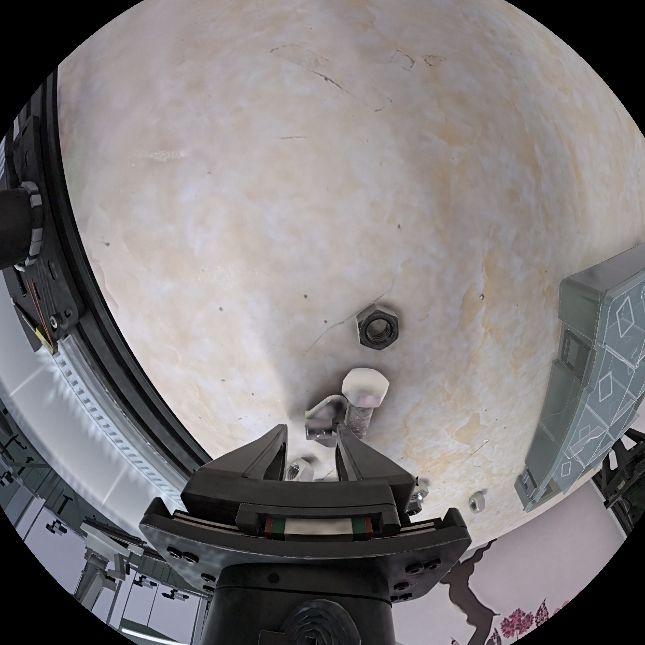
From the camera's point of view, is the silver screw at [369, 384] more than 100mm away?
Yes
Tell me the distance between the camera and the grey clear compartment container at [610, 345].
116mm
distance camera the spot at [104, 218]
110mm
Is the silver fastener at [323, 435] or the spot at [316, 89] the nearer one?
The spot at [316, 89]
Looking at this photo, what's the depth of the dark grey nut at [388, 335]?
131mm
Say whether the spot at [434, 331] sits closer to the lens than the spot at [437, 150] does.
No
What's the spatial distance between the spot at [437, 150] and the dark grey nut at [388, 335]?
102mm
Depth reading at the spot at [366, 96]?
90mm
